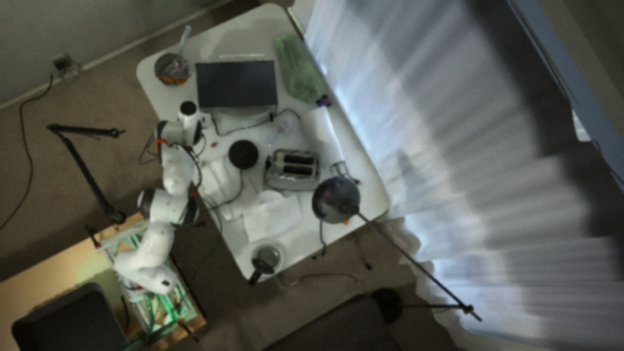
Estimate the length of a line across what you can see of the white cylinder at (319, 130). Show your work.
Real size ≈ 28.7 cm
Opposite edges: (312, 111), (334, 166)
Size in the image = √((334 - 312)² + (166 - 111)²) = 59 px
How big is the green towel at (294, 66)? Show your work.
Real size ≈ 37.0 cm
Opposite edges: (279, 36), (313, 103)
Size in the image = √((313 - 279)² + (103 - 36)²) = 75 px
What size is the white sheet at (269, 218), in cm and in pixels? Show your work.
Real size ≈ 26.5 cm
Opposite edges: (244, 225), (299, 211)
Size in the image = √((299 - 244)² + (225 - 211)²) = 57 px
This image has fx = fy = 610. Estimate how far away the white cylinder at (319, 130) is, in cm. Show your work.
Depth = focal length × real size / size in the image = 610 × 28.7 / 59 = 296.7 cm
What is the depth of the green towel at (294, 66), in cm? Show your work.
Depth = focal length × real size / size in the image = 610 × 37.0 / 75 = 300.9 cm
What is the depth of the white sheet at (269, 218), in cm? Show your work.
Depth = focal length × real size / size in the image = 610 × 26.5 / 57 = 283.6 cm
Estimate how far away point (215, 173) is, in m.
2.868
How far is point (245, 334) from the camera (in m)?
3.503
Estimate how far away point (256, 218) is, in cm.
285.7
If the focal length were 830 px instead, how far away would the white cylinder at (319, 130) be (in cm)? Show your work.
Depth = focal length × real size / size in the image = 830 × 28.7 / 59 = 403.7 cm
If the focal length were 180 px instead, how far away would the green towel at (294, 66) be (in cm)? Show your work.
Depth = focal length × real size / size in the image = 180 × 37.0 / 75 = 88.8 cm
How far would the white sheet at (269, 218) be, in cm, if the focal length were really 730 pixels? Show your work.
Depth = focal length × real size / size in the image = 730 × 26.5 / 57 = 339.4 cm
